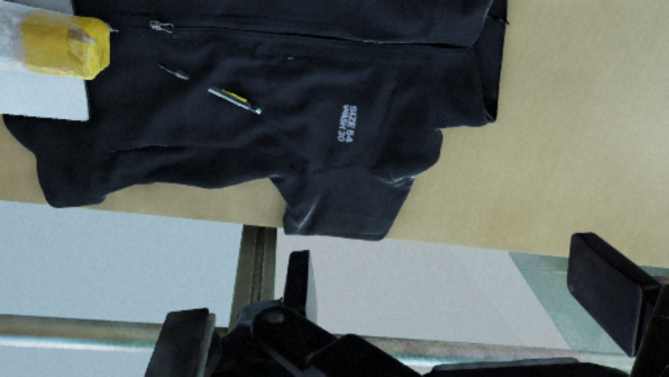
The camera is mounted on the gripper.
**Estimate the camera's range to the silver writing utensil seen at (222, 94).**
Close to 621 mm.

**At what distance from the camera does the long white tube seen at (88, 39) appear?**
About 523 mm.

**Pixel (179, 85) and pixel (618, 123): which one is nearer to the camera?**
pixel (179, 85)

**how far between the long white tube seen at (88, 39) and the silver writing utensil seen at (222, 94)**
Close to 165 mm.

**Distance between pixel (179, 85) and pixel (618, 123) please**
My estimate is 653 mm.

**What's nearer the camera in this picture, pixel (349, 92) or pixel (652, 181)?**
The nearer one is pixel (349, 92).

